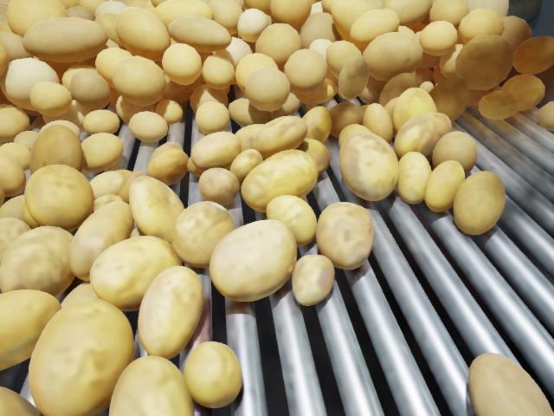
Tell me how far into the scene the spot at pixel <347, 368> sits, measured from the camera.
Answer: 210 millimetres
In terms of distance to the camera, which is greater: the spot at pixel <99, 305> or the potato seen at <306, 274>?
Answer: the potato seen at <306, 274>
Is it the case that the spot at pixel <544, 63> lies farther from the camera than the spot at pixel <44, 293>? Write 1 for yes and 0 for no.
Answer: 1
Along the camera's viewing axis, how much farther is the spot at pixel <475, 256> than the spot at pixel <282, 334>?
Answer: 43 millimetres
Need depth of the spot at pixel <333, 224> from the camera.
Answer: 255 millimetres
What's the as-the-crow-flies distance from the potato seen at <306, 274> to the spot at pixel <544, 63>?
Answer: 413 millimetres
